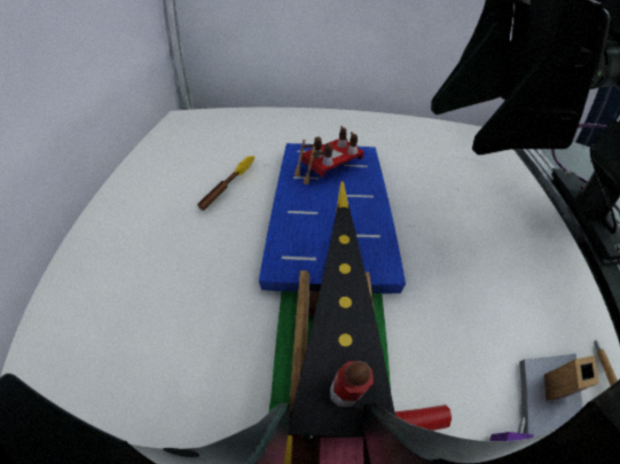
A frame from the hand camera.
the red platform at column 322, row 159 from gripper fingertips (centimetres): 24.5
